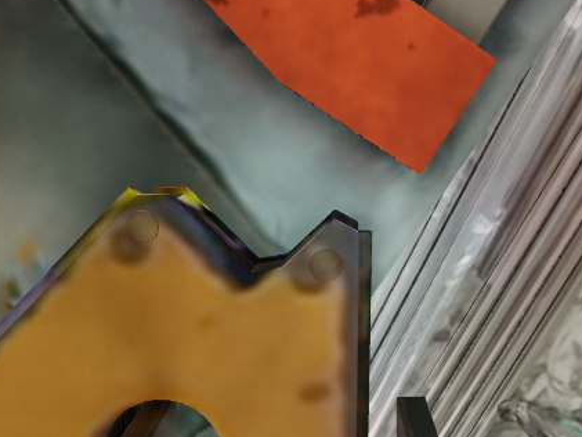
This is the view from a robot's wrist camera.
from the fingertips, is the spot at pixel (31, 219) under 19 cm away
Write 1 for yes and 0 for no.
Answer: 1
In image terms, is the spot at pixel (133, 166) left of the end effector? Write 1 for yes and 0 for no.
Answer: 1
Do we move right or left to line up with the spot at pixel (199, 429)?
Answer: Left
